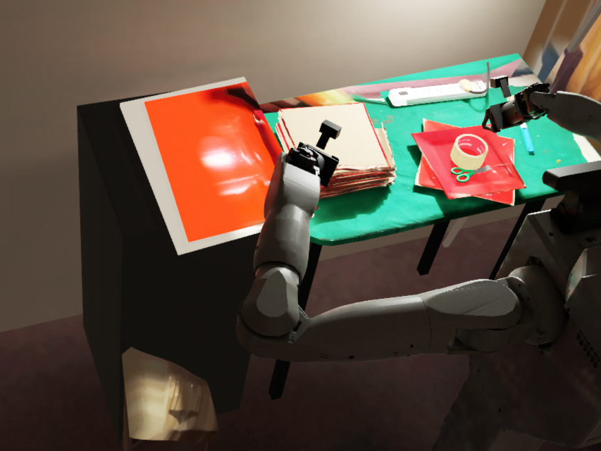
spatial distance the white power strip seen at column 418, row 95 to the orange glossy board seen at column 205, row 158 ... 2 ft
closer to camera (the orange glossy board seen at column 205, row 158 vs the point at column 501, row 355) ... the point at column 501, row 355
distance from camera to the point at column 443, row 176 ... 8 ft
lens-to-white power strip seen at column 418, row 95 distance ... 9 ft
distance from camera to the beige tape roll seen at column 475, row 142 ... 9 ft
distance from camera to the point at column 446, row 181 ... 8 ft
